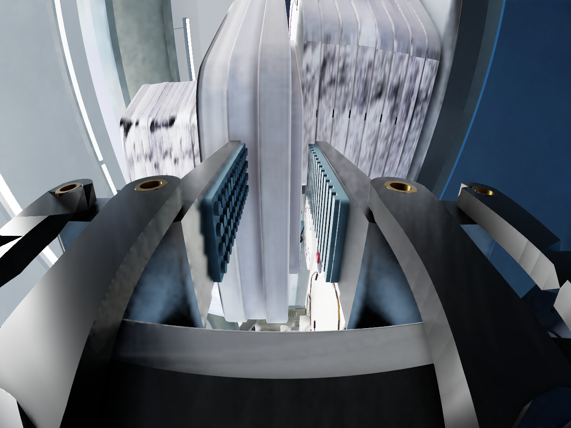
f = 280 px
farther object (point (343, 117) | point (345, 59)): point (343, 117)
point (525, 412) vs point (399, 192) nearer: point (525, 412)
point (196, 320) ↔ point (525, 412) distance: 5.5 centimeters
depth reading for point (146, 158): 44.9 centimeters
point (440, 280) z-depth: 2.3 centimeters
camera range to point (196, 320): 5.2 centimeters
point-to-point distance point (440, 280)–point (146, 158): 51.2 centimeters
